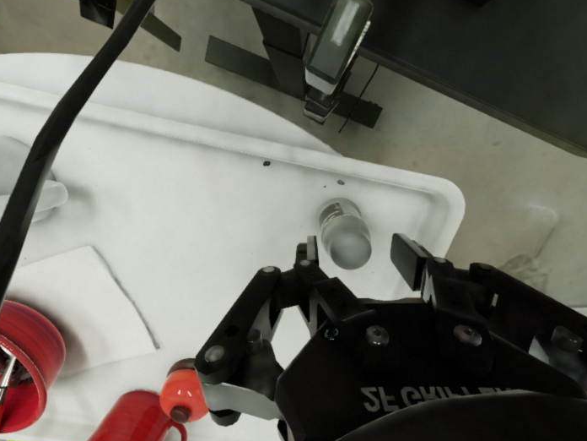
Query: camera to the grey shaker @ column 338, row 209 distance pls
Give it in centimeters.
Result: I'd estimate 19.4 cm.
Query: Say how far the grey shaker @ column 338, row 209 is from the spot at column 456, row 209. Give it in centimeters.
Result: 9.8 cm
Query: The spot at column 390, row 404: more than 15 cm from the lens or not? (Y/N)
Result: N
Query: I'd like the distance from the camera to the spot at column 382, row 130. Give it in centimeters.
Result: It's 86.4 cm away.
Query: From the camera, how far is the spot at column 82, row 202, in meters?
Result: Its depth is about 0.232 m.
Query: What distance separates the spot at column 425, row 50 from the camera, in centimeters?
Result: 13.1 cm or so.
